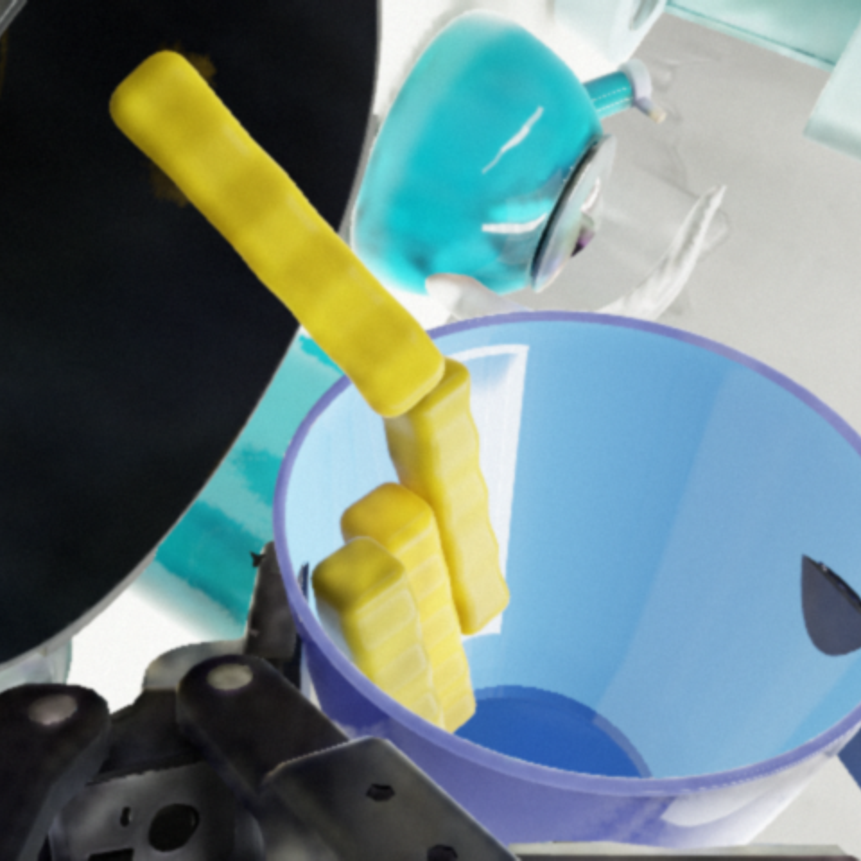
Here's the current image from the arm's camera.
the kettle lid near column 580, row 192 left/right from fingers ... Right 62 mm.
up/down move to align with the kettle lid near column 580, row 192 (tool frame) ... Up 32 mm.
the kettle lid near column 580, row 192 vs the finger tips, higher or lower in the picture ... Higher.
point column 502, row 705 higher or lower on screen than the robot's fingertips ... Lower.
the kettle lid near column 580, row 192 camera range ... 431 mm.
